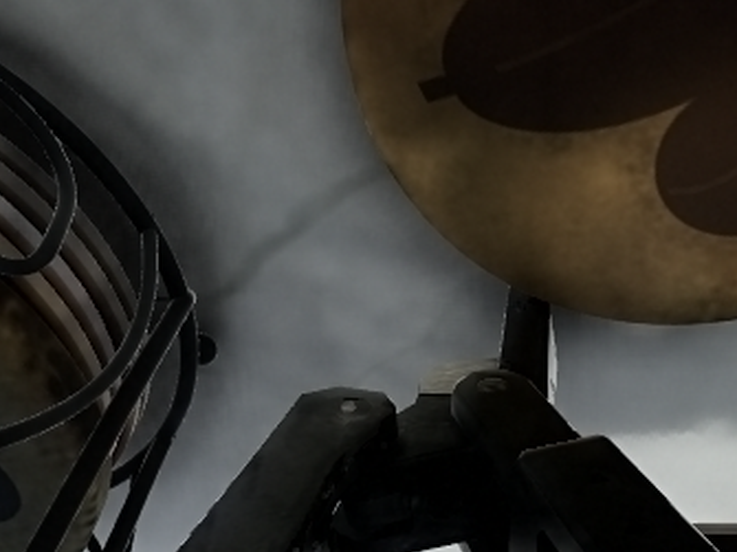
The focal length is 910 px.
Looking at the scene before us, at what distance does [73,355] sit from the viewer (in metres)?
0.146

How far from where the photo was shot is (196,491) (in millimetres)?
209

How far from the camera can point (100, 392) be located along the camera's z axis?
125mm

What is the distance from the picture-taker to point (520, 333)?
14.2 centimetres

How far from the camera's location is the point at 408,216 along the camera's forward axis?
0.157 m

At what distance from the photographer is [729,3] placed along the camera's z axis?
0.117 m

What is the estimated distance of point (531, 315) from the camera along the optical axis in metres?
0.147

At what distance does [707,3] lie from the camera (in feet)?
0.386
